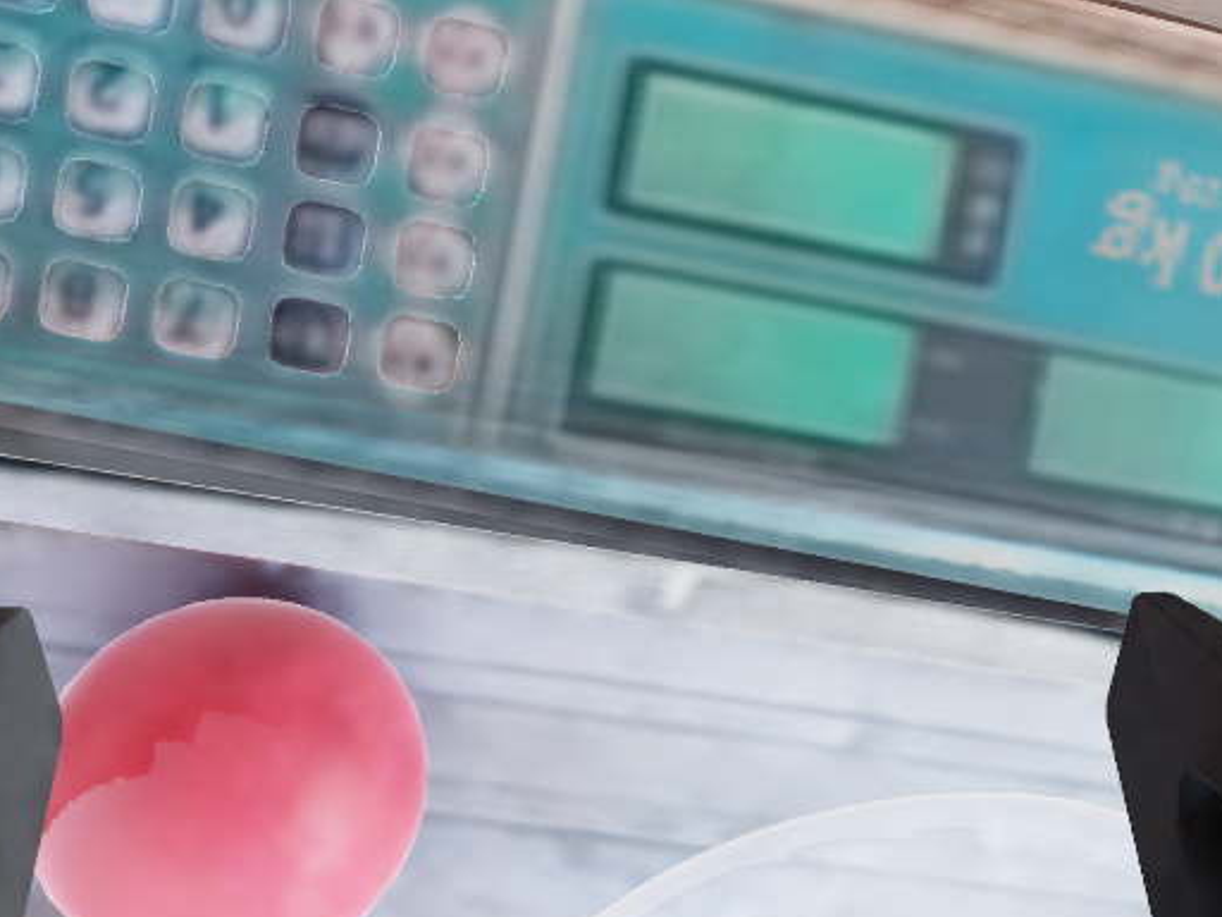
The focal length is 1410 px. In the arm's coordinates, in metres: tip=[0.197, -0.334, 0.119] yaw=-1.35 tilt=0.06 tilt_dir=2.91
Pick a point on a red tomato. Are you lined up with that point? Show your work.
Red tomato: pixel (194, 760)
Spot straight below the gripper: (608, 22)
Offset right in the picture ≈ -0.053 m
Offset up in the picture ≈ -0.060 m
Picture right, in the arm's axes = (cos(yaw), sin(yaw)) = (cos(-1.35), sin(-1.35)) = (0.219, -0.976)
Picture up, in the arm's axes = (-sin(yaw), cos(yaw)) = (0.976, 0.219)
Move = offset right × picture right + offset up × picture up = -0.053 × (0.219, -0.976) + (-0.060) × (0.976, 0.219) = (-0.070, 0.039) m
Goal = tip + move = (0.197, -0.334) + (-0.070, 0.039) = (0.127, -0.295) m
Length of the move = √((-0.070)² + 0.039²) = 0.080 m
Lined up (within 0.02 m)? 0.080 ≥ 0.02, so no
